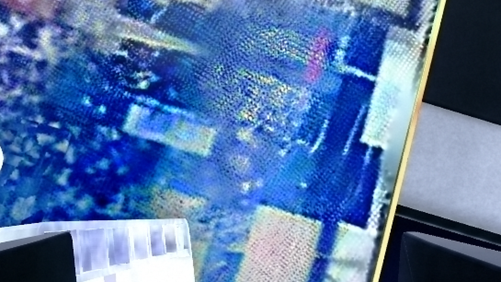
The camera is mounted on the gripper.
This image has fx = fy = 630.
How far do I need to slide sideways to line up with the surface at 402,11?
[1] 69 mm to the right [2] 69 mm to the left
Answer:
[1]
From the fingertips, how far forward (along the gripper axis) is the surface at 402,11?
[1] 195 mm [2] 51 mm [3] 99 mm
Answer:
[1]
